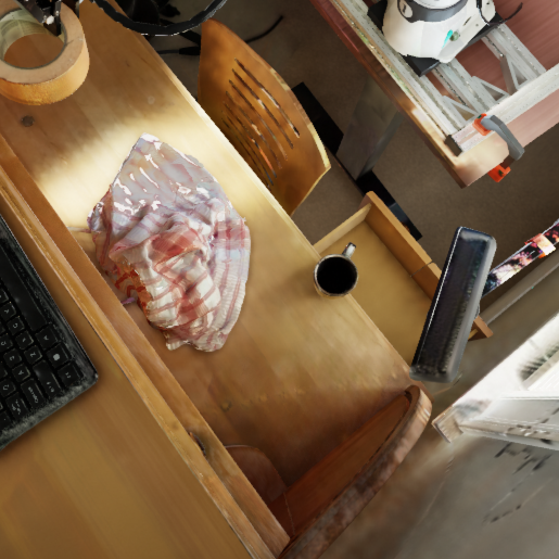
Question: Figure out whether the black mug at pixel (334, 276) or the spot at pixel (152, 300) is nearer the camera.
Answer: spot at pixel (152, 300)

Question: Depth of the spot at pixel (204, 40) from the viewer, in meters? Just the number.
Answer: 1.25

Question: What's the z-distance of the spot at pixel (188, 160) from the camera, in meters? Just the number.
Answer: 1.16

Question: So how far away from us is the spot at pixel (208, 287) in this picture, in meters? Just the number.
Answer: 1.04

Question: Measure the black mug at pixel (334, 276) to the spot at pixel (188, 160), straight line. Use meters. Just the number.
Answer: 0.35

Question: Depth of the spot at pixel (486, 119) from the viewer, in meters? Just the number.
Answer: 1.13

